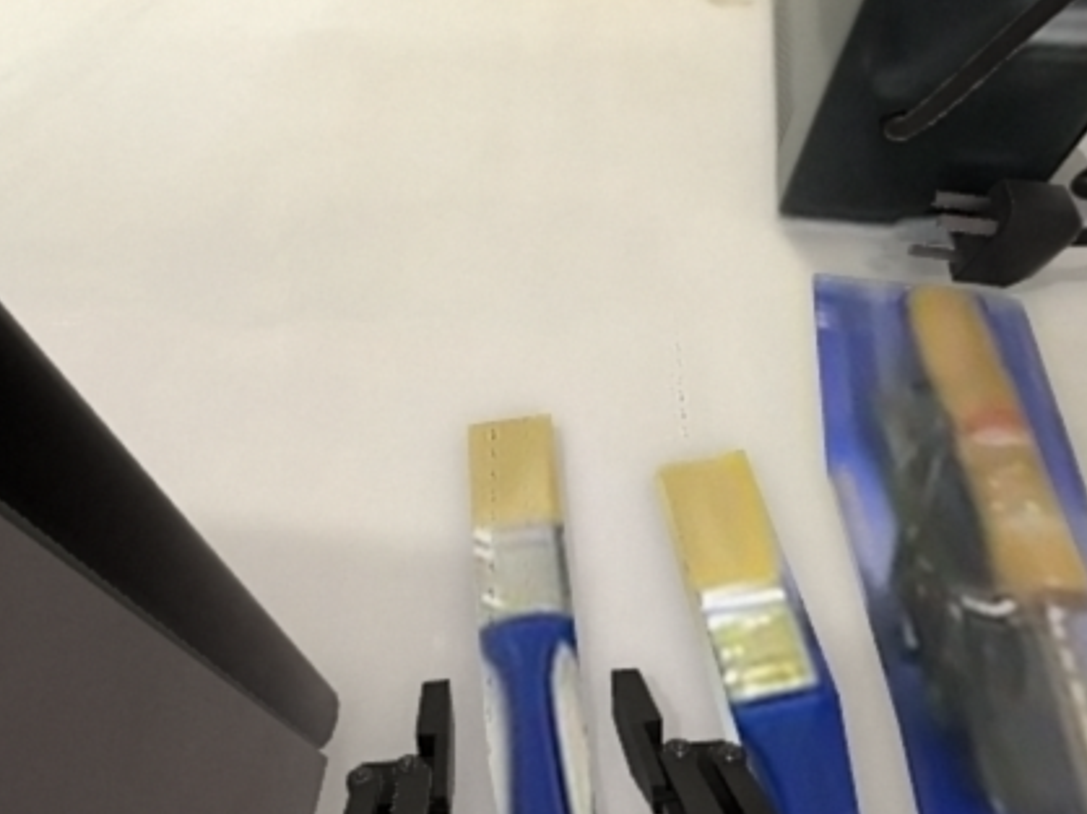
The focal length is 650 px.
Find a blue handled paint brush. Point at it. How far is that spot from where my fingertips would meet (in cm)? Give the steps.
Where the fingertips would meet: at (533, 708), depth ≈ 16.9 cm
Blue handled paint brush: at (526, 659), depth ≈ 17.7 cm
Ahead = object depth − fingertip depth = 17.7 − 16.9 = 0.8 cm
Right of the fingertips ≈ -0.1 cm
Down from the fingertips ≈ -0.9 cm
Total distance = √(ahead² + right² + down²) = √(0.8² + (-0.1)² + (-0.9)²) = 1.2 cm
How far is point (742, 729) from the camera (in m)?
0.164
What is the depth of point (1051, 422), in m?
0.218
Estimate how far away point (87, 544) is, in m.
0.073
